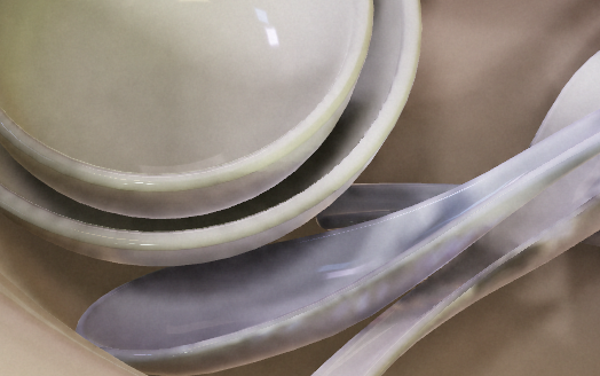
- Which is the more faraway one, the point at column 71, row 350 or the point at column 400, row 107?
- the point at column 400, row 107
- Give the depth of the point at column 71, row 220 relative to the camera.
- about 31.2 centimeters
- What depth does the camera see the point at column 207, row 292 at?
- about 33.2 centimeters
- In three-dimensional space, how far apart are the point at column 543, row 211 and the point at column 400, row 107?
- about 4.0 centimeters
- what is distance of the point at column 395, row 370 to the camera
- about 34.5 centimeters
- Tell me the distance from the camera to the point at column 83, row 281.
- about 34.9 centimeters
